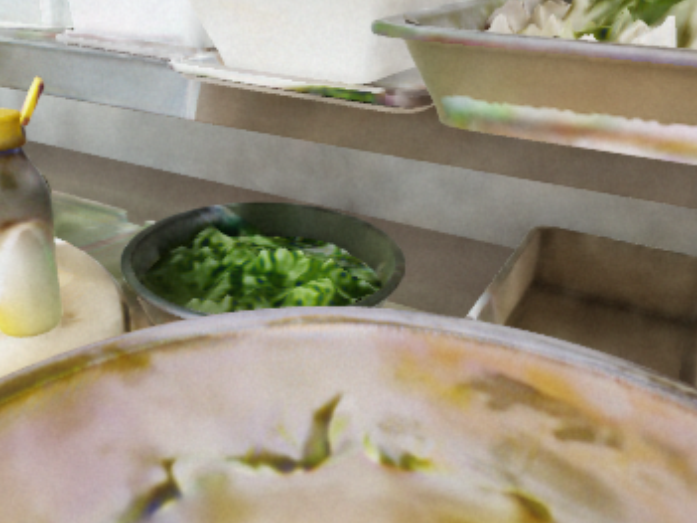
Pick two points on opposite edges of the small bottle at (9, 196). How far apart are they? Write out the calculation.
Real size ≈ 15.7 cm
Edge pixels: (2, 107), (22, 337)
Apparent size = √((22 − 2)² + (337 − 107)²) = 231 px
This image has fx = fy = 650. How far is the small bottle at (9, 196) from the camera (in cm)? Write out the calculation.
Depth = focal length × real size / apparent size = 650 × 15.7 / 231 = 44.2 cm
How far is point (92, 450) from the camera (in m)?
0.293
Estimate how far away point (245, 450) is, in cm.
32.9
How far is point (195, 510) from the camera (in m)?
0.321
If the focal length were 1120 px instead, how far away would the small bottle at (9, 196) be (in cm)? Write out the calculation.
Depth = focal length × real size / apparent size = 1120 × 15.7 / 231 = 76.1 cm
